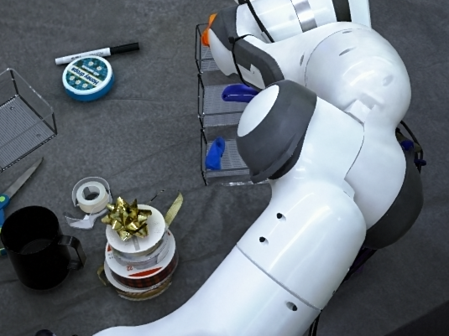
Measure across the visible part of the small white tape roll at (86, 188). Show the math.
Physical size ≈ 8.3 cm
Edges: (76, 227), (101, 177)
Size in pixels = √((101 − 76)² + (227 − 177)²) = 56 px
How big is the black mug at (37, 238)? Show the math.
Physical size ≈ 11.9 cm
Edges: (22, 207), (61, 283)
Size in pixels = √((61 − 22)² + (283 − 207)²) = 85 px
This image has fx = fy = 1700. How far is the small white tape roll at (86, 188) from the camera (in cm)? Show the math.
Depth = focal length × physical size ÷ size in pixels = 1700 × 8.3 ÷ 56 = 252.0 cm
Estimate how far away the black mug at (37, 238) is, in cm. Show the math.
Depth = focal length × physical size ÷ size in pixels = 1700 × 11.9 ÷ 85 = 238.0 cm
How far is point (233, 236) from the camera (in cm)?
238.4
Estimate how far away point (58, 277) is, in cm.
236.4
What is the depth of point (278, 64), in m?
1.99
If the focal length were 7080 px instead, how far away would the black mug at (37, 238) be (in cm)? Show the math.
Depth = focal length × physical size ÷ size in pixels = 7080 × 11.9 ÷ 85 = 991.2 cm
